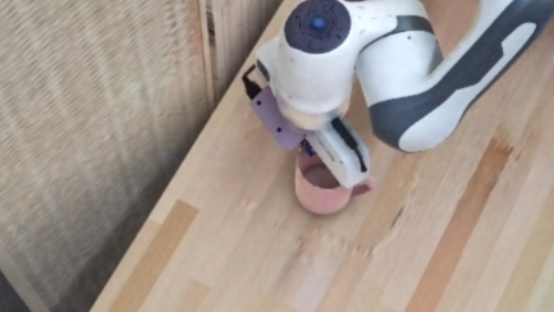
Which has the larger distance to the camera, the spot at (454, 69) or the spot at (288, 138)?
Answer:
the spot at (288, 138)
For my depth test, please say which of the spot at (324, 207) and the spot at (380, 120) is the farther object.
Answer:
the spot at (324, 207)
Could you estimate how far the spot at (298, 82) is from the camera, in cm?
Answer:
approximately 116.5 cm
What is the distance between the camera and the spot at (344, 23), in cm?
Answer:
approximately 112.0 cm
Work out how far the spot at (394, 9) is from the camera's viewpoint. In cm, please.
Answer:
approximately 116.4 cm
